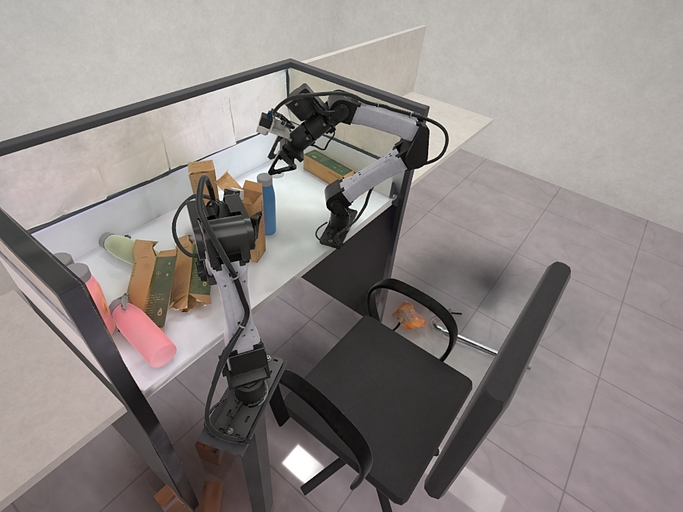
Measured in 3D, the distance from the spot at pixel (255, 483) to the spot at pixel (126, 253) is 72 cm.
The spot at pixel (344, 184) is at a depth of 120 cm.
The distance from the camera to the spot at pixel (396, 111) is 107 cm.
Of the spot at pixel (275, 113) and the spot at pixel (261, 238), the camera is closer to the spot at pixel (275, 113).
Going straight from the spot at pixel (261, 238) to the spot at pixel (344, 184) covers 29 cm.
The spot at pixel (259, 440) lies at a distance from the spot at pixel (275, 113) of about 78 cm.
